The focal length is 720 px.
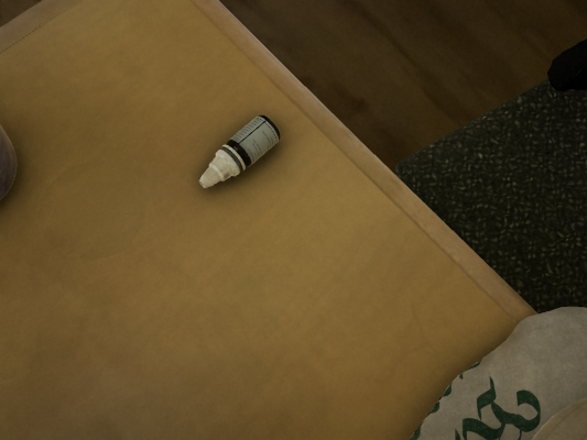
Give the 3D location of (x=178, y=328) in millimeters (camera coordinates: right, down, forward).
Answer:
(-81, 76, 504)

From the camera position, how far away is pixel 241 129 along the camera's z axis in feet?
1.77

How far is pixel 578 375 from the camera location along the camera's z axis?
0.46 metres

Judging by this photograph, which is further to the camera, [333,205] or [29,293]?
[333,205]

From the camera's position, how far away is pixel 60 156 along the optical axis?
0.53 metres

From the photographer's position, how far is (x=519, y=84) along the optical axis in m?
1.53

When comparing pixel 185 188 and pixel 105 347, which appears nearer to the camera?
pixel 105 347

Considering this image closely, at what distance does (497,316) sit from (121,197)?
293 millimetres

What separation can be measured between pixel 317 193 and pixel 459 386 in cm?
17.6

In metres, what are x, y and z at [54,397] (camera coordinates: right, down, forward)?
(-0.160, 0.119, 0.479)

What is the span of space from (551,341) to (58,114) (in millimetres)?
389

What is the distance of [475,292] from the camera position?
54.0cm

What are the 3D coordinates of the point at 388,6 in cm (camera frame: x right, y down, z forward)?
(20.4, -46.2, 154.7)

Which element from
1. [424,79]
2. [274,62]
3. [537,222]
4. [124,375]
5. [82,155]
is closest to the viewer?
[124,375]

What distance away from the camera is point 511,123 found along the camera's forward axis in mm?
941

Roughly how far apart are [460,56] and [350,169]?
106.5cm

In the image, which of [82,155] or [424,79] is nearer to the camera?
[82,155]

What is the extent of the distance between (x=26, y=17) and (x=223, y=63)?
0.521 feet

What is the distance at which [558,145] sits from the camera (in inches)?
37.02

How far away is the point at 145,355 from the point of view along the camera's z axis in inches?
19.48

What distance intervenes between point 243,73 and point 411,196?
0.17m

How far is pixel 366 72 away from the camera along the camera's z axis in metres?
1.49

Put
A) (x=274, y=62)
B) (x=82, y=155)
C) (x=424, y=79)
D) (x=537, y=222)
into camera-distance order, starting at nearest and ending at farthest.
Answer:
(x=82, y=155)
(x=274, y=62)
(x=537, y=222)
(x=424, y=79)
